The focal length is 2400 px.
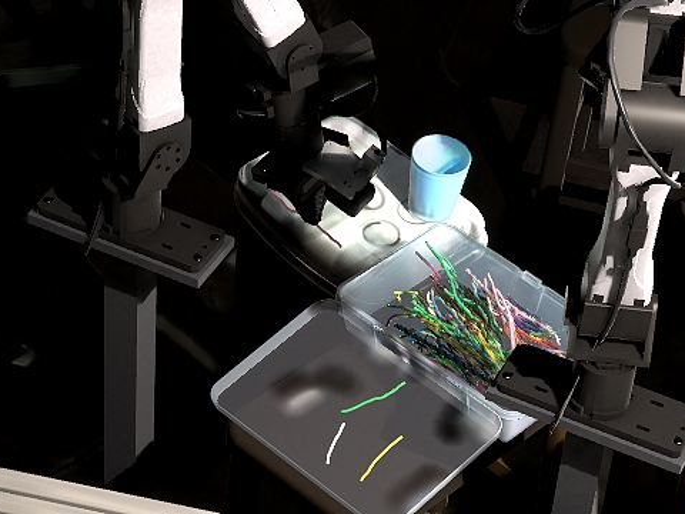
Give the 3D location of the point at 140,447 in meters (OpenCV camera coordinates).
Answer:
(-0.234, 0.220, 2.770)

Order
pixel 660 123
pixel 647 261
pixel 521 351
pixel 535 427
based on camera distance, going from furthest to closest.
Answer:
pixel 535 427, pixel 521 351, pixel 647 261, pixel 660 123

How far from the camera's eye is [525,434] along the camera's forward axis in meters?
2.646

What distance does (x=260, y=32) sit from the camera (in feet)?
8.107

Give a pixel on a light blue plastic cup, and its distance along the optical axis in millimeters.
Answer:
(428, 173), 2862 millimeters

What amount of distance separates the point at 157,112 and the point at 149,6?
13.2 cm

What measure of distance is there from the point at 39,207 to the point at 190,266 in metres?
0.186

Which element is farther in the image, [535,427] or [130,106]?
[535,427]

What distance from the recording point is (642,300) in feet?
7.550

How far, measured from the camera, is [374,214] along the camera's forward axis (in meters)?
2.926

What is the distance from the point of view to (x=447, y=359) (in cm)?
268.9

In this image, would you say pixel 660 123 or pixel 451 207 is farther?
pixel 451 207

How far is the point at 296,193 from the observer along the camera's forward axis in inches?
102.49

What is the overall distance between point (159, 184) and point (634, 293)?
20.67 inches

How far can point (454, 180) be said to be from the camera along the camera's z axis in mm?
2872

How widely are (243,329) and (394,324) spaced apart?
1.481 feet

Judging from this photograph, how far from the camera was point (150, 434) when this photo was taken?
2786 millimetres

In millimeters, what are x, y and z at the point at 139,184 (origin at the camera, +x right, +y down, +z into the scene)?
(-211, -75, 2483)
